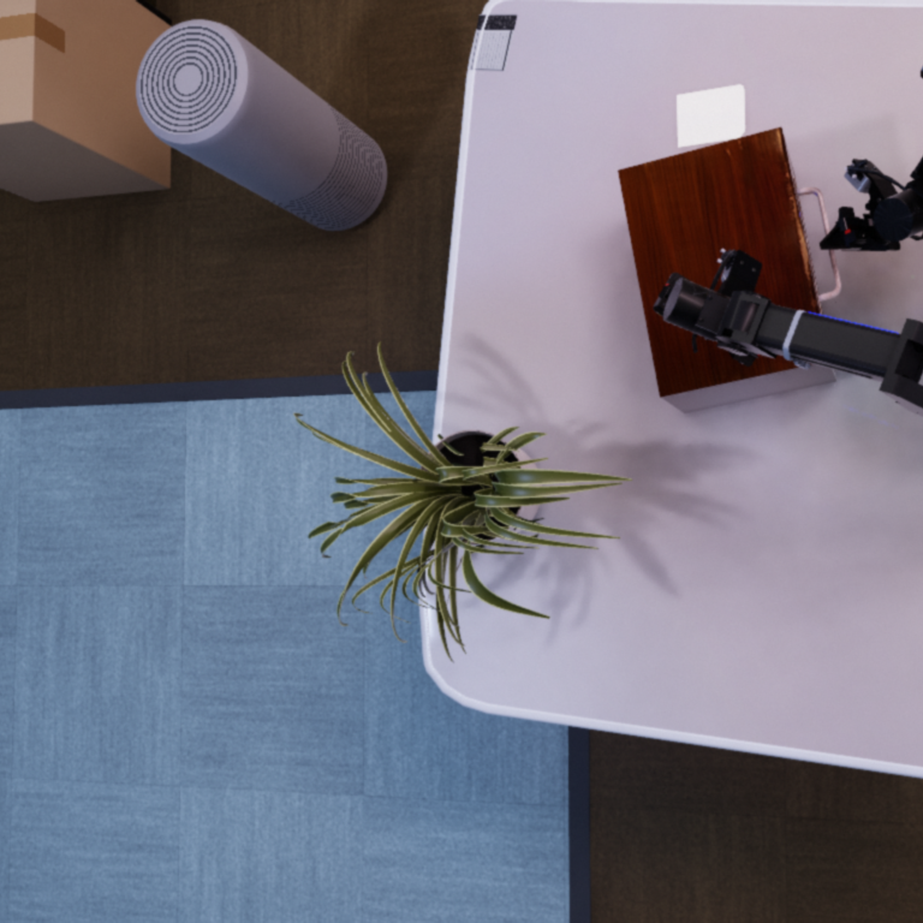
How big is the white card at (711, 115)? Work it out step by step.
True span ~ 11.4 cm
Edges: (676, 121), (744, 110)
Span in the image = sqrt((744 - 676)**2 + (121 - 110)**2) = 69 px
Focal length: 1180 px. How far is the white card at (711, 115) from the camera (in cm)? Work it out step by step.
Depth = focal length * true span / span in the image = 1180 * 11.4 / 69 = 195.0 cm
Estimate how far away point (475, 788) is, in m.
2.77
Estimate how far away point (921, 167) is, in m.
1.60
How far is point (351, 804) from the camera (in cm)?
284.4
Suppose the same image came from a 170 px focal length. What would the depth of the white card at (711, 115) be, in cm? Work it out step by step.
Depth = focal length * true span / span in the image = 170 * 11.4 / 69 = 28.1 cm
